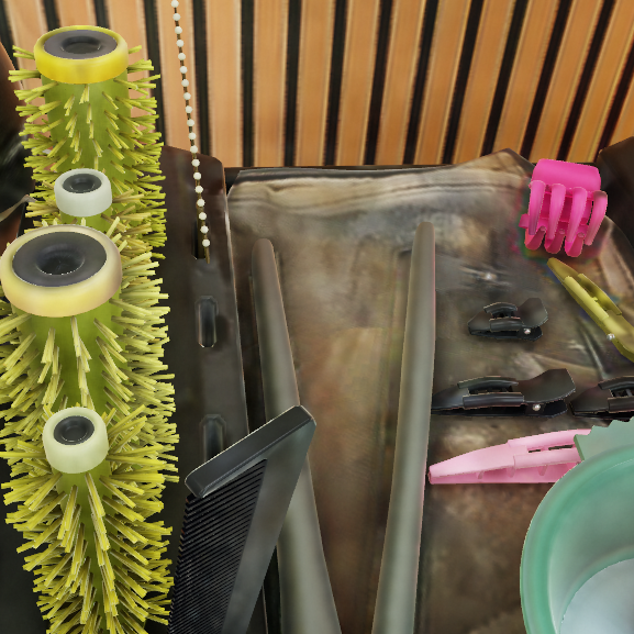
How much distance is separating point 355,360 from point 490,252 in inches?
4.22

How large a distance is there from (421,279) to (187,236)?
0.349ft

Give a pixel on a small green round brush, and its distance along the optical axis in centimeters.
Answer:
(77,480), 18.1 centimeters

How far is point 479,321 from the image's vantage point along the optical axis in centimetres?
37.6

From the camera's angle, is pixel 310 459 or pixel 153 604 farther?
pixel 310 459

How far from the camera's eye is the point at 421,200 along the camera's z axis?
430 millimetres

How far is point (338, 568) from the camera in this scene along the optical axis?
28.6 cm

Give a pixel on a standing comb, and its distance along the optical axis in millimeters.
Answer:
[210,597], 172 millimeters

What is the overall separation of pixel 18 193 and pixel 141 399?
0.577ft

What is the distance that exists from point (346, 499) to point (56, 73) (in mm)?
183

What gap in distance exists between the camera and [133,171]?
0.315 metres

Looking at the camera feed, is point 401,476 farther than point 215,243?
No

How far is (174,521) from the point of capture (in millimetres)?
262

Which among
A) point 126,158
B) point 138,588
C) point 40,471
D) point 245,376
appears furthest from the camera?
point 245,376

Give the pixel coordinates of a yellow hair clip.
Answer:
(614, 329)

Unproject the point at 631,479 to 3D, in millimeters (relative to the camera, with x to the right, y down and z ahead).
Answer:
(99, 52, 263)

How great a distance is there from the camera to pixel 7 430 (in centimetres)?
22.7

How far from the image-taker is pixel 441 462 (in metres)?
0.324

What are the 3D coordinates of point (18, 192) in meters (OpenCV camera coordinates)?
(-0.135, -0.056, 0.373)

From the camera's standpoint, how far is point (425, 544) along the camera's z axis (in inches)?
11.62
